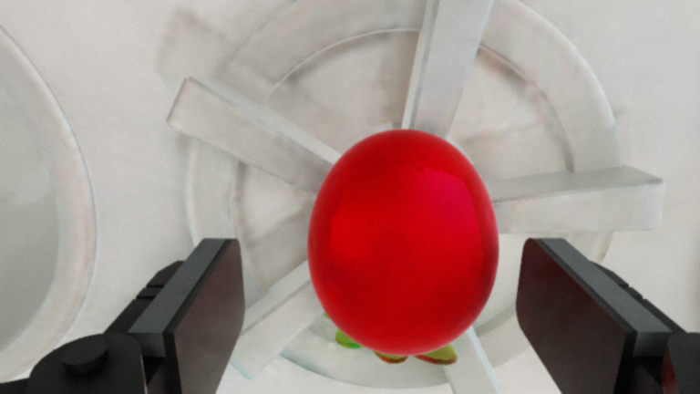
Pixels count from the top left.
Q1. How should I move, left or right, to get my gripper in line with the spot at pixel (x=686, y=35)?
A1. right

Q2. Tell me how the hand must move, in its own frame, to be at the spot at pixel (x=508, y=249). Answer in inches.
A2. 1.7 in right, then 0.5 in down, then 1.7 in forward

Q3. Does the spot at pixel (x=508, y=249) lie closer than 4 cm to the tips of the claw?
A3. no

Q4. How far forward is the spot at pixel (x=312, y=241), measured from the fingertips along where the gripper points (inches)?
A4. 0.3 in

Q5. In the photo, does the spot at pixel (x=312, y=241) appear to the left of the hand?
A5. yes

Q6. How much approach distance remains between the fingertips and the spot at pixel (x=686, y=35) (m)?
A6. 0.043 m

